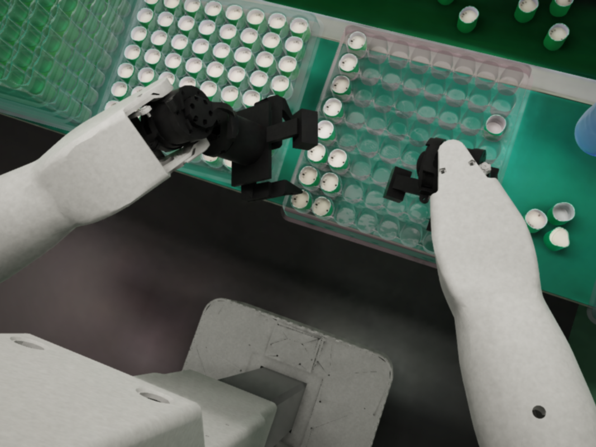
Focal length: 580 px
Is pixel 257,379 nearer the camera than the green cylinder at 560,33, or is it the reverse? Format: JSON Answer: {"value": "green cylinder at 560,33"}
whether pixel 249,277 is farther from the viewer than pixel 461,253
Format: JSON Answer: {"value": true}
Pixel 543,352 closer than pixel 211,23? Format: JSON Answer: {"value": true}
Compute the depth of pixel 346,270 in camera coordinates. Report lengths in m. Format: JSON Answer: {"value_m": 1.660}
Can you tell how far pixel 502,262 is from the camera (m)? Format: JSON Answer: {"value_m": 0.545}
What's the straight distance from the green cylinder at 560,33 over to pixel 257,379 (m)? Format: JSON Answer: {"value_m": 0.848}
